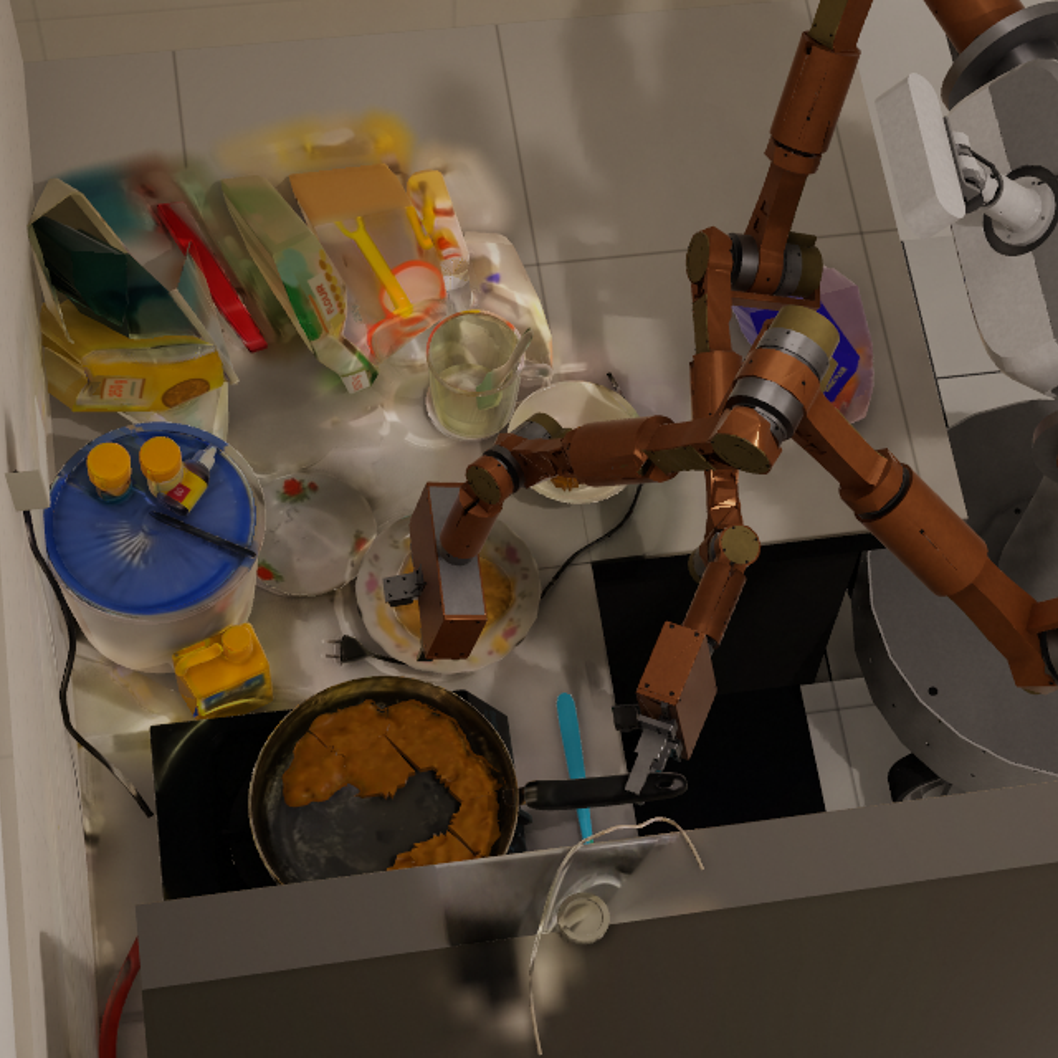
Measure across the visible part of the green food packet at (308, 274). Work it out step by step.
True size ≈ 7.7 cm
Edge pixels: (274, 295), (330, 261)
Size in pixels = sqrt((330 - 274)^2 + (295 - 261)^2) = 66 px
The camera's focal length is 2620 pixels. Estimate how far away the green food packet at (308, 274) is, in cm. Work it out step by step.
Depth = focal length * true size / size in pixels = 2620 * 7.7 / 66 = 305.7 cm
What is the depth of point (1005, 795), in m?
2.244
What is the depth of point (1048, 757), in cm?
325.5
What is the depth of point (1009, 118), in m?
2.542
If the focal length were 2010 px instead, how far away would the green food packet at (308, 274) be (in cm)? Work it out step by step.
Depth = focal length * true size / size in pixels = 2010 * 7.7 / 66 = 234.5 cm
